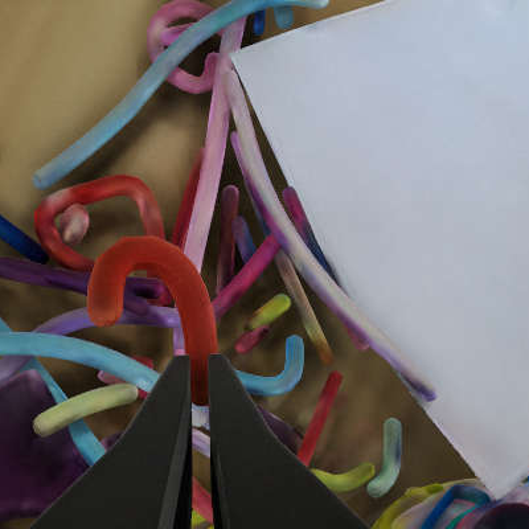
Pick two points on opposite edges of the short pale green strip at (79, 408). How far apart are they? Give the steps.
Actual size ≈ 3.3 cm
Opposite edges: (33, 427), (136, 386)
Size in the image = sqrt((136 - 33)^2 + (427 - 386)^2) = 111 px
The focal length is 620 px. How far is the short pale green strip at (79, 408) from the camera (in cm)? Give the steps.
Depth = focal length * actual size / size in the image = 620 * 3.3 / 111 = 18.4 cm
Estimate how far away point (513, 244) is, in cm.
23.6
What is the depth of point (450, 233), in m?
0.228
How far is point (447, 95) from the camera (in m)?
0.229
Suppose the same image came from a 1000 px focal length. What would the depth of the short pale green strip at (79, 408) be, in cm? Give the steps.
Depth = focal length * actual size / size in the image = 1000 * 3.3 / 111 = 29.7 cm
